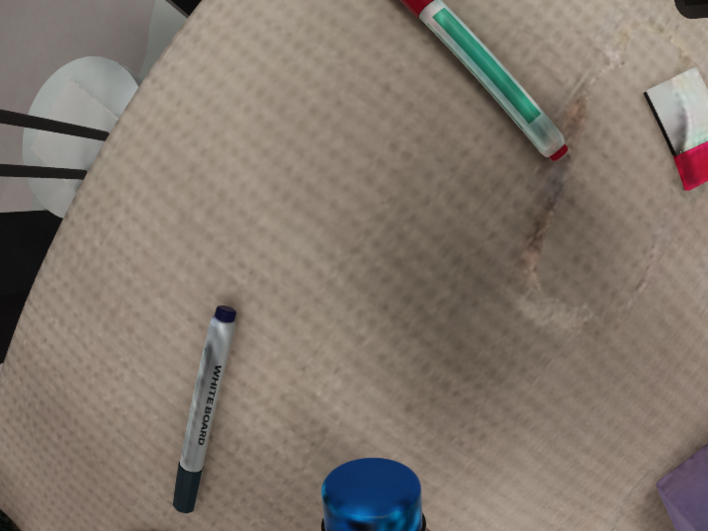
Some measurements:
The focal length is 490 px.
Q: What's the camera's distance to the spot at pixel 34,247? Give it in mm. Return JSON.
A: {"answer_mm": 565}
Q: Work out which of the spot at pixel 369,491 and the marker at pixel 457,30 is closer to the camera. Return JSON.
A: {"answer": "spot at pixel 369,491"}
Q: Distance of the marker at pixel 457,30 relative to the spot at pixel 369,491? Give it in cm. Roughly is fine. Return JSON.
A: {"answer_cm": 21}
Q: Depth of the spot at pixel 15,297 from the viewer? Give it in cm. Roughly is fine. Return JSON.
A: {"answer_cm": 48}
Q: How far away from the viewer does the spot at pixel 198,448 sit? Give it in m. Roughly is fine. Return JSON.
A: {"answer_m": 0.27}
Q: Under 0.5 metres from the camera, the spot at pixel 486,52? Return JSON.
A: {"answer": true}
